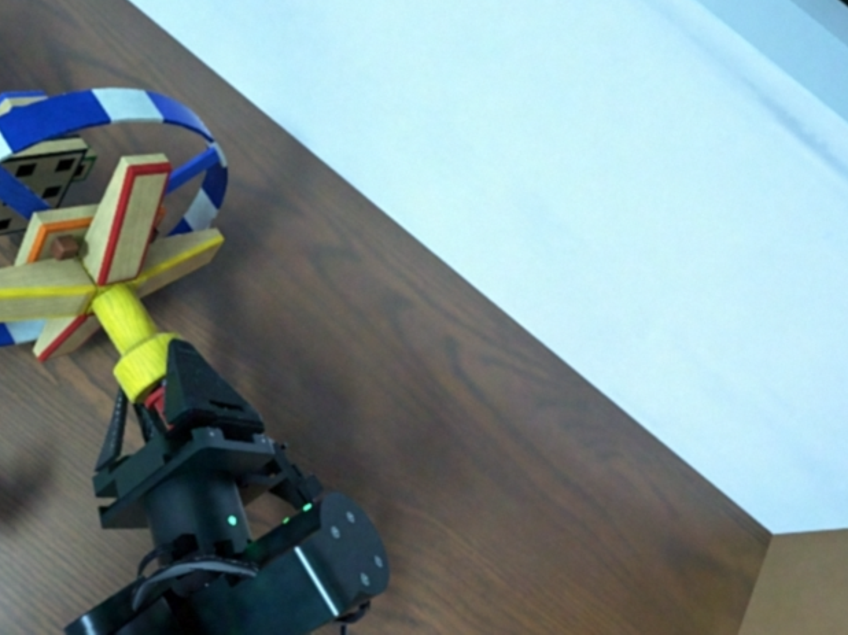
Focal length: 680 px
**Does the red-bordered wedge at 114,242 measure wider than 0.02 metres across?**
Yes.

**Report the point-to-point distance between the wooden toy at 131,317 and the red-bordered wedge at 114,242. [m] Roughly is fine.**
They're about 0.06 metres apart.

